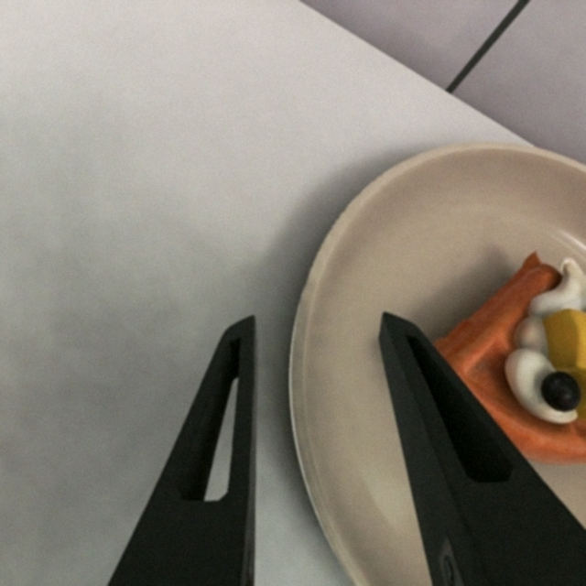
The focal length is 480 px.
Estimate, in the real 3D scene, the distance from pixel 376,446 to pixel 294,270.
[A] 3.1 in
[B] 4.4 in
Answer: [A]
Can you tell if pixel 454,305 is more than 4 in away from the camera?
[A] No
[B] Yes
Answer: [B]
what's the real distance pixel 57,555 to pixel 454,305
[A] 7.0 in
[B] 14.5 in
Answer: [A]
Is pixel 242,9 nearer the camera than pixel 57,555, or is it the reverse?
[A] pixel 57,555
[B] pixel 242,9
Answer: [A]
How far away from the viewer does pixel 376,446 sit?
[A] 12.3 in
[B] 20.6 in
[C] 34.5 in
[D] 7.3 in
Answer: [D]
Tell me which of pixel 294,270 and pixel 253,384 sits nearer to the lens.
[A] pixel 253,384
[B] pixel 294,270
Answer: [A]
